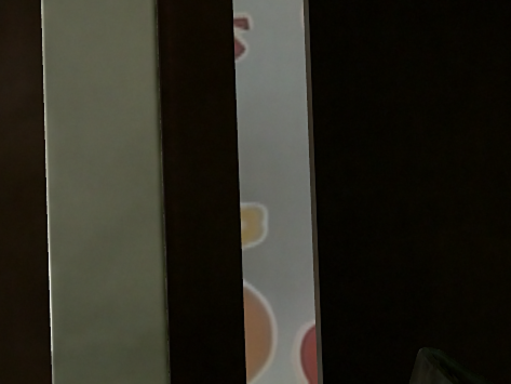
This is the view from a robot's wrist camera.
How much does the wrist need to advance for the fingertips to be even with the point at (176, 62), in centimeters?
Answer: Approximately 1.9 centimeters.
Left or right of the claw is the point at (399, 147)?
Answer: Right.
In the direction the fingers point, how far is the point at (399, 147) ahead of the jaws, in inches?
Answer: Approximately 7.3 inches.
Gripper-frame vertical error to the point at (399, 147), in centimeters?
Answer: Down: 2.5 centimeters.
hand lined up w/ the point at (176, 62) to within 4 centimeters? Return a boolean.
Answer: False
